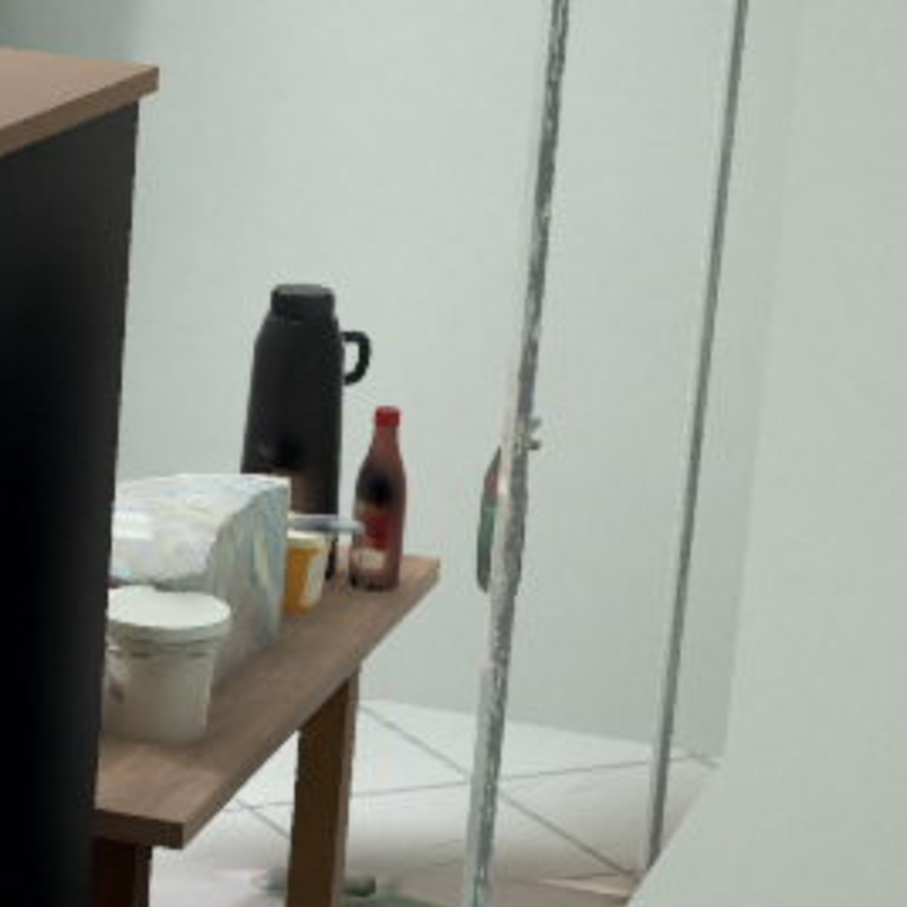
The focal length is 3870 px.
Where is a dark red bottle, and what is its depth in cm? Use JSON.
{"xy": [384, 577], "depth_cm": 392.5}
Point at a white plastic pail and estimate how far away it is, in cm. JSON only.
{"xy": [167, 705], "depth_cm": 341.3}
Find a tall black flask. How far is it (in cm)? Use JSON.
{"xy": [279, 397], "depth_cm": 389.0}
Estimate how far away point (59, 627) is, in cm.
304.3
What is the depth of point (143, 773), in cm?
335.4
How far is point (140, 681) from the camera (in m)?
3.407
